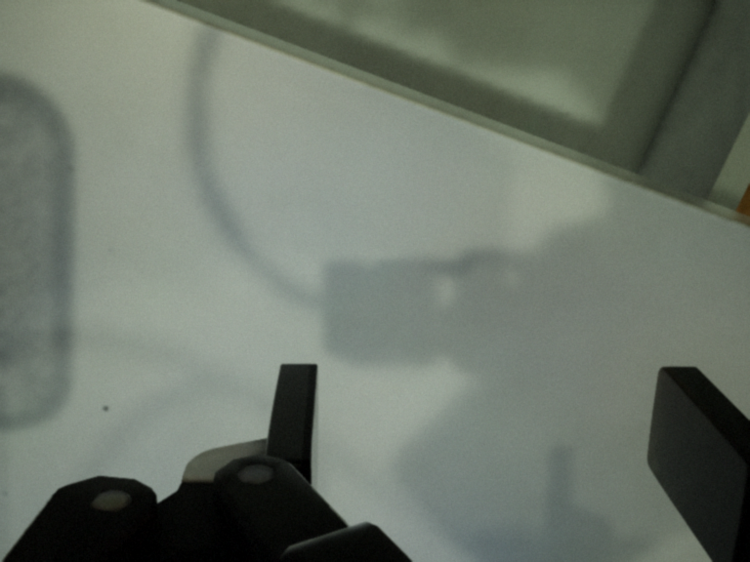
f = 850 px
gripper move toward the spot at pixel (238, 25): 6 cm to the left, then 7 cm up, then 10 cm forward
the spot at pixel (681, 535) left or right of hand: right
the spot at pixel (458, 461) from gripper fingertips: 10 cm
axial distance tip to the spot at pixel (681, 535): 7 cm
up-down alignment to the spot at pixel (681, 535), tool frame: 9 cm down
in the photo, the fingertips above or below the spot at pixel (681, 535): above
